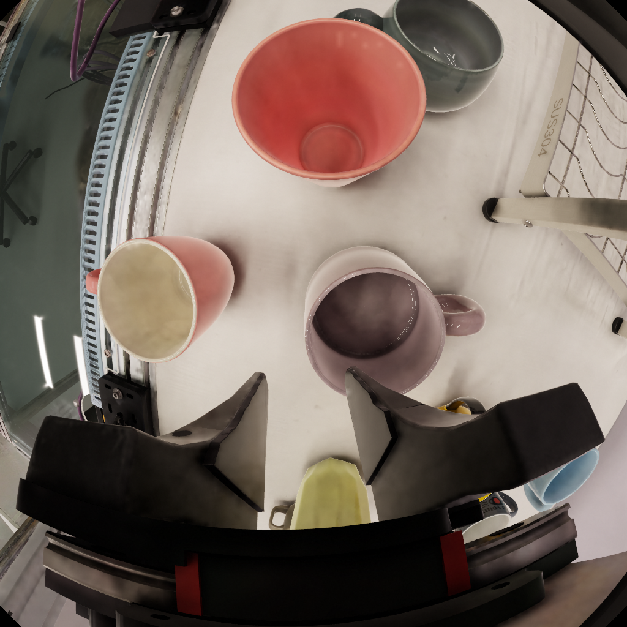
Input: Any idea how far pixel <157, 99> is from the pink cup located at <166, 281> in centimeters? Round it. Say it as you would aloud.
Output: Twenty centimetres
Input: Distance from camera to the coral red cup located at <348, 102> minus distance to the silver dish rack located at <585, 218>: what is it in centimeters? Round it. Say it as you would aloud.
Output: Six centimetres
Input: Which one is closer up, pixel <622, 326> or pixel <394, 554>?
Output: Pixel <394, 554>
